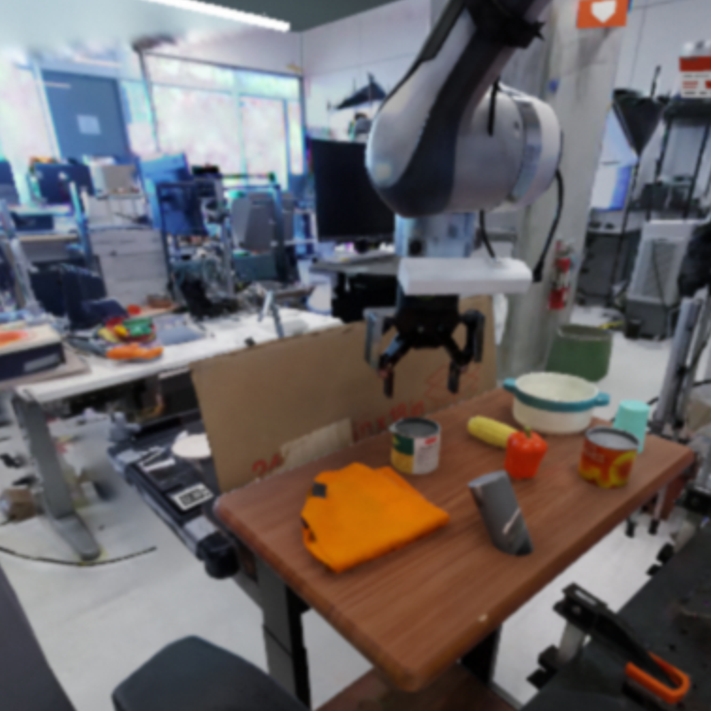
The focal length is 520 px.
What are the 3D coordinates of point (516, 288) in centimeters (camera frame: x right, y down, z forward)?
(16.7, -6.2, 55.2)

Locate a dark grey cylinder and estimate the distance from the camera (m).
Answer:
(508, 538), 0.507 m

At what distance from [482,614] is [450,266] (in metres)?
0.338

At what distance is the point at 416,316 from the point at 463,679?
93.6 cm

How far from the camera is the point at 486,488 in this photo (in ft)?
1.682

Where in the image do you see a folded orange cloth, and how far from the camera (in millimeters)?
(343, 506), 567 millimeters

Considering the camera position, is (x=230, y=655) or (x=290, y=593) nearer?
(x=230, y=655)

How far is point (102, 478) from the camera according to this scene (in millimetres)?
2180

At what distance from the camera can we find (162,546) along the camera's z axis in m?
1.710

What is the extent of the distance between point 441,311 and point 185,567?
1.384m

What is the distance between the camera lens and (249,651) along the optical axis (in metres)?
1.257

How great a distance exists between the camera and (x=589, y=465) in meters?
0.639

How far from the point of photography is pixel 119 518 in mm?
1885

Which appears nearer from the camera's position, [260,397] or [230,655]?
[230,655]

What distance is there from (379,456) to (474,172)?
1.302 feet

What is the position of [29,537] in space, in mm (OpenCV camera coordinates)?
(-1161, 658, 1782)

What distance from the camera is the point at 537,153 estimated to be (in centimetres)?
48.2

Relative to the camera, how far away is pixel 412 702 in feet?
3.380

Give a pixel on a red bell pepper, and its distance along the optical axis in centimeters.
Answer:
(527, 448), 62.7 centimeters

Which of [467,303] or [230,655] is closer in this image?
[230,655]
